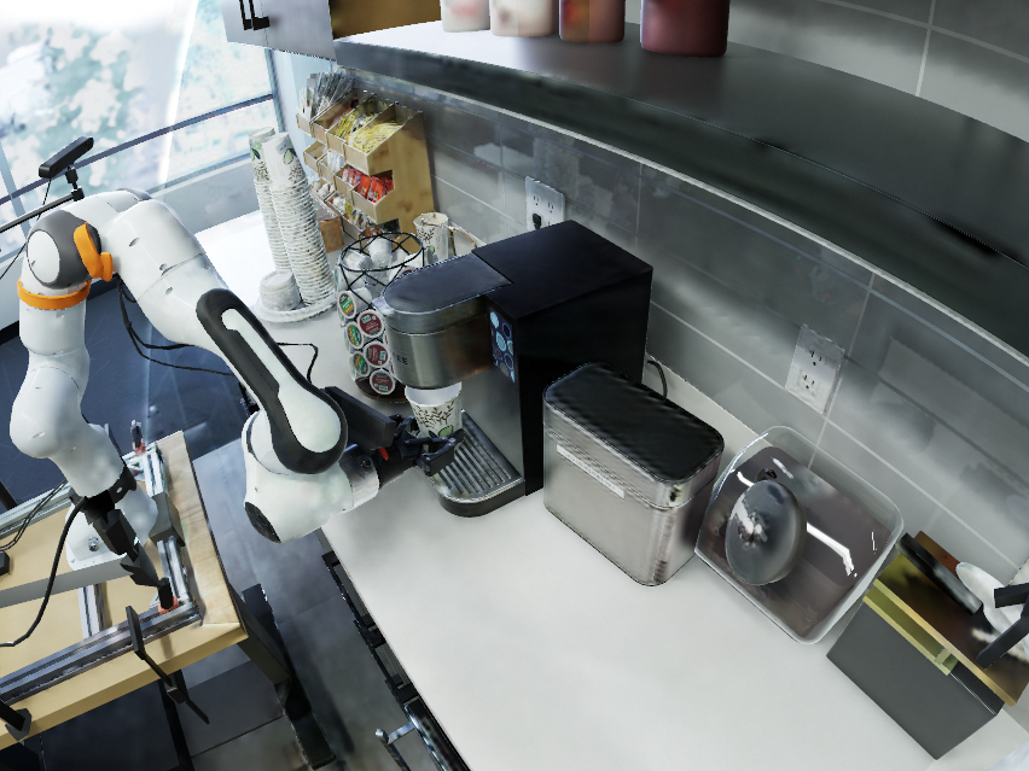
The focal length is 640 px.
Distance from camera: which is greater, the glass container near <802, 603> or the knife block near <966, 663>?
The glass container.
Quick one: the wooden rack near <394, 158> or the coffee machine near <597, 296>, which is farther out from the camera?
The wooden rack.
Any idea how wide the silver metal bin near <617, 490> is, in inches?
9.8 in.
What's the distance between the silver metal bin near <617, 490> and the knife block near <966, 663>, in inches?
18.6 in.
